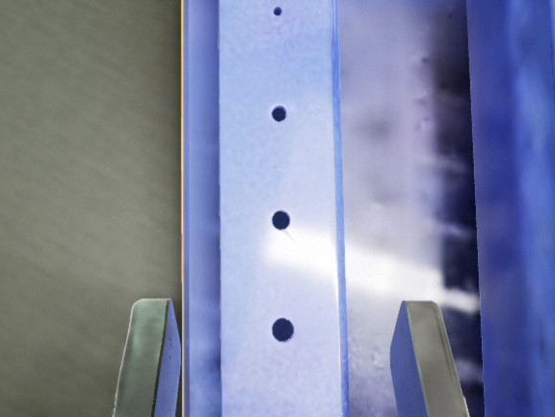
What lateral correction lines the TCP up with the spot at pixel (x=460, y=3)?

Should be 6.1 centimetres to the right.

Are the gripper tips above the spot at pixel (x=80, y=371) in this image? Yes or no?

Yes.

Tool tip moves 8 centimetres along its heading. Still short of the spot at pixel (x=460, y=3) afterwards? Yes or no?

yes

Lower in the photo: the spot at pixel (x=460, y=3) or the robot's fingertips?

The robot's fingertips are lower in the photo.

